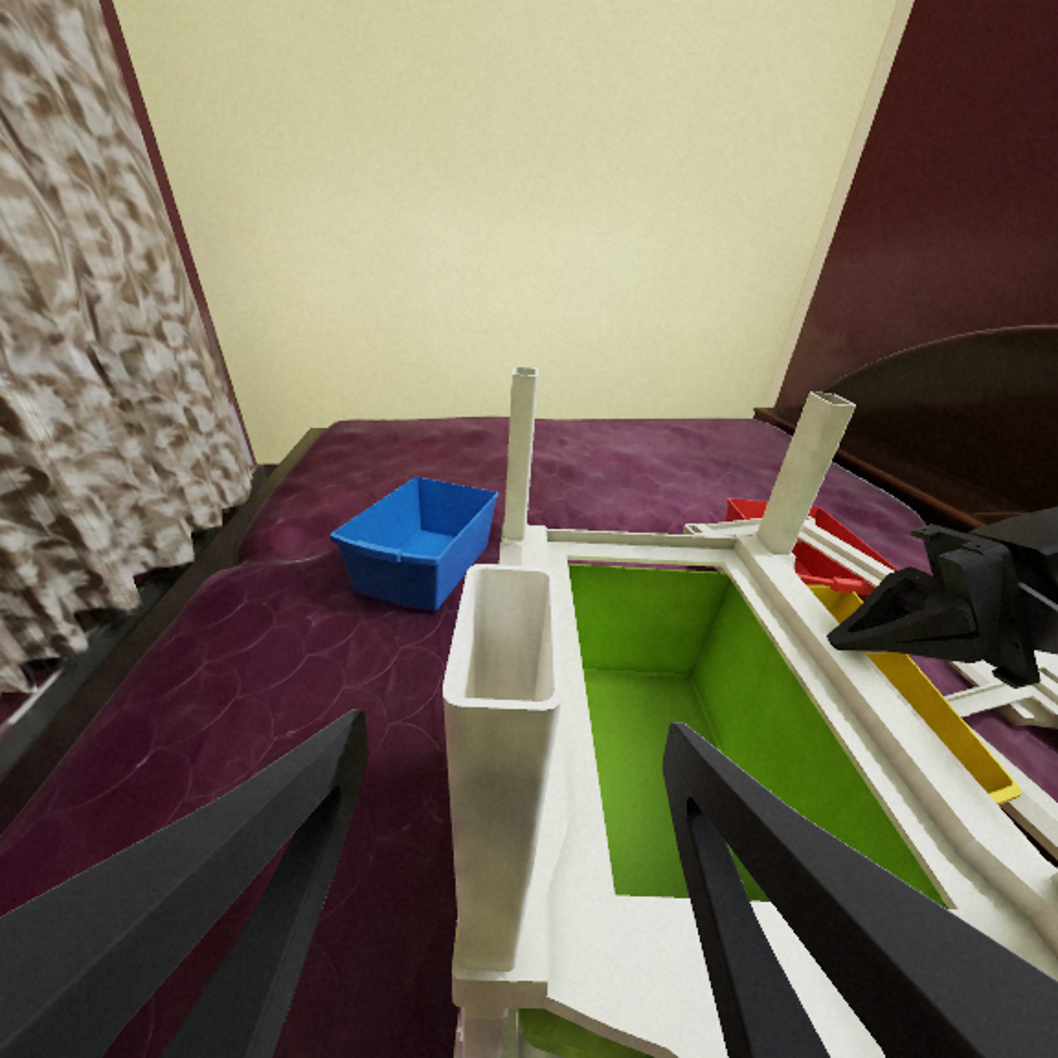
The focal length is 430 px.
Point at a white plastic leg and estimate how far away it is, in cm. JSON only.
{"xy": [515, 741], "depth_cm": 7.6}
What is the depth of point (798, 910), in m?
0.055
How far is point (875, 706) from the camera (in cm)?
27.4
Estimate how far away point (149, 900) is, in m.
0.045
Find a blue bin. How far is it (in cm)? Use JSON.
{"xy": [430, 559], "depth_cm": 79.5}
